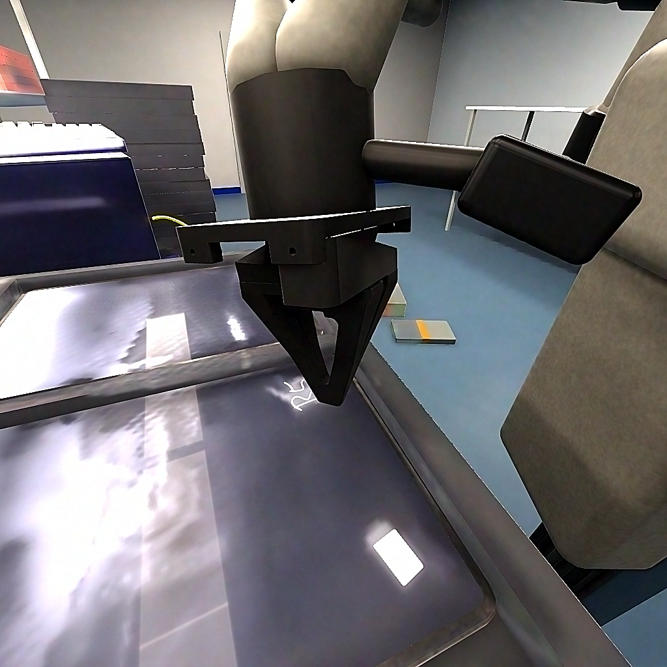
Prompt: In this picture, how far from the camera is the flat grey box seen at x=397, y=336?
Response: 2.136 metres

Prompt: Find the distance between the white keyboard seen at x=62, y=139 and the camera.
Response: 0.488 metres

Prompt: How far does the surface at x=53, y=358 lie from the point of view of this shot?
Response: 0.240 metres

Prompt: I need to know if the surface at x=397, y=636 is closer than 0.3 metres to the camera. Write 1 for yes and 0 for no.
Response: 1

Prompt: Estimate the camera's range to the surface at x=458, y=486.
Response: 0.153 metres

